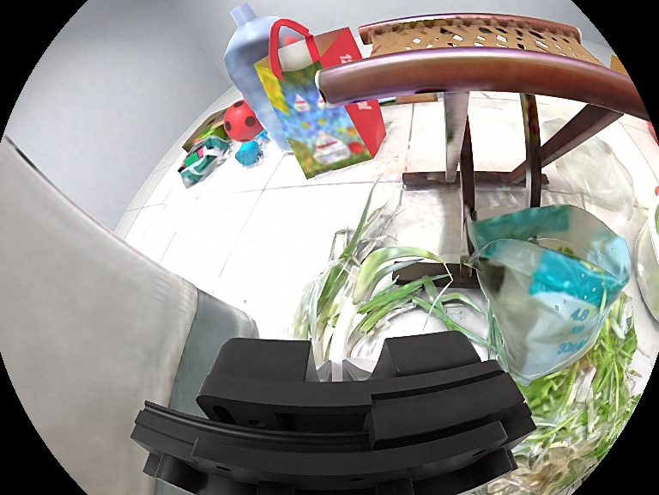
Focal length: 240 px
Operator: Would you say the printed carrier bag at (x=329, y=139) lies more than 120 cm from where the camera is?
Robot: No
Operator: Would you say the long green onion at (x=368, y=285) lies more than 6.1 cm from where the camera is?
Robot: Yes
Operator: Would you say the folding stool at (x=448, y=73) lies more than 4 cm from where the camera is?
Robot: Yes
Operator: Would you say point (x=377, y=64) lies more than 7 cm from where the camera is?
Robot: Yes
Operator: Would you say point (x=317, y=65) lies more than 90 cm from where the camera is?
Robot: No
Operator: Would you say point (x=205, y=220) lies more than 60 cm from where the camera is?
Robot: Yes
